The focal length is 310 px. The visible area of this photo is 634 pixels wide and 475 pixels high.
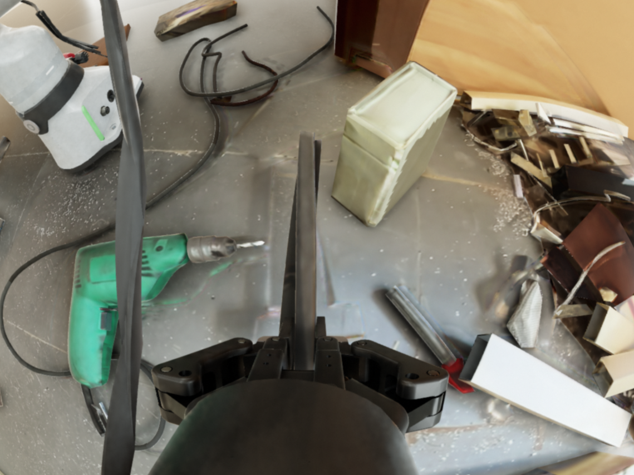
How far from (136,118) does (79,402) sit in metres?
0.448

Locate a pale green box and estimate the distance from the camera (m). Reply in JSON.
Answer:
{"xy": [375, 153], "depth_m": 0.262}

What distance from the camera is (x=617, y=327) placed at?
0.266 metres

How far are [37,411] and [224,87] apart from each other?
0.637 metres

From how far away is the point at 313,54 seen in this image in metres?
0.493

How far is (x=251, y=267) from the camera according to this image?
1.198 feet

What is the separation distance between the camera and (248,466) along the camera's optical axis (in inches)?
1.61

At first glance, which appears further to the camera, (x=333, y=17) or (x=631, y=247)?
(x=333, y=17)

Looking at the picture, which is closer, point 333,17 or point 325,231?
point 325,231

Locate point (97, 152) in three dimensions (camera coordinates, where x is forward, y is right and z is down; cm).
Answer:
(40.2, -36.4, -14.3)

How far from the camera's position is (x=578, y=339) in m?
0.315

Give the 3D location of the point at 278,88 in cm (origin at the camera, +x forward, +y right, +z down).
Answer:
(47.8, -6.6, -25.6)

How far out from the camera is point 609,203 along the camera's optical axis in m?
0.331

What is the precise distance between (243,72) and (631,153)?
2.793ft

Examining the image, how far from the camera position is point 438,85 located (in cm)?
27.3

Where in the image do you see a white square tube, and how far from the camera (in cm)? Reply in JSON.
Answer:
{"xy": [510, 382], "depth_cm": 26.8}

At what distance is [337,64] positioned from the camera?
19.82 inches

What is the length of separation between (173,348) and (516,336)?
0.432m

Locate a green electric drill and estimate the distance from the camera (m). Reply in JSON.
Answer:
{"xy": [93, 354], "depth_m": 0.280}

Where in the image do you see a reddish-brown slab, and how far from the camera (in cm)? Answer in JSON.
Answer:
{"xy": [589, 241], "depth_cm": 32.2}
